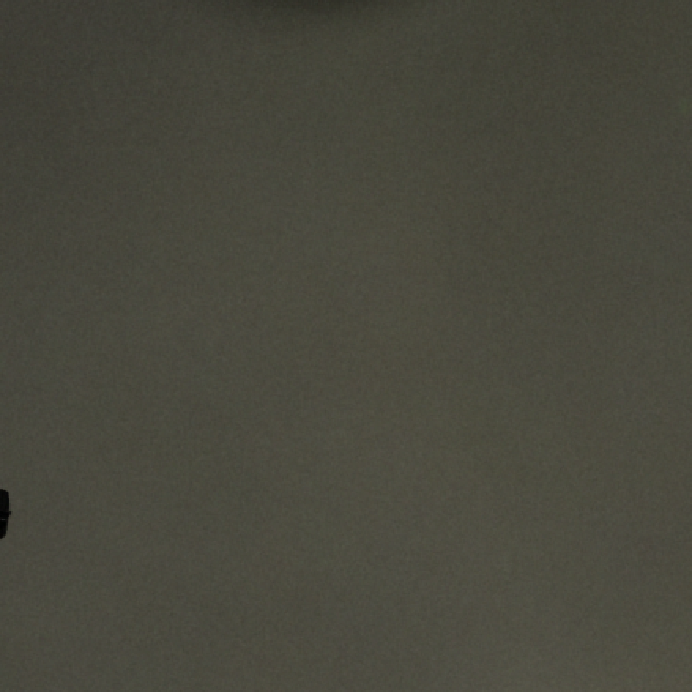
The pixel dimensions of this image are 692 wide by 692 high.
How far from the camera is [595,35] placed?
0.337 m

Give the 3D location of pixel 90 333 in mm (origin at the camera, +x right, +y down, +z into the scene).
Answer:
(-43, -2, 344)

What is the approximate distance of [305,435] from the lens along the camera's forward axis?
0.341 meters

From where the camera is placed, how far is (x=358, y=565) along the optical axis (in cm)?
34.0

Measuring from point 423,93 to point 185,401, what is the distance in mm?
65

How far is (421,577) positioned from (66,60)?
10.6 cm

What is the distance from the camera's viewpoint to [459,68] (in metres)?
0.339

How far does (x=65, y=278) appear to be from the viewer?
1.129 ft

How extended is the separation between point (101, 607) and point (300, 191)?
7.8 centimetres

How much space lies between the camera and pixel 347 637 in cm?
34.1

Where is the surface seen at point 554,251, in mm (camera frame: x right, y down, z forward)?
(35, -16, 338)

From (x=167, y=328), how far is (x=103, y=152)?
1.26 inches

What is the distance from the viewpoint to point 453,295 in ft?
1.113

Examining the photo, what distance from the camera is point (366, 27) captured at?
0.340 m

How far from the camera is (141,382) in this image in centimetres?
34.3

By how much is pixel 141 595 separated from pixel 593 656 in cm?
7.7

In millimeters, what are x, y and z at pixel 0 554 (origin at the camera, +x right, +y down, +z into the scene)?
(-59, 35, 345)
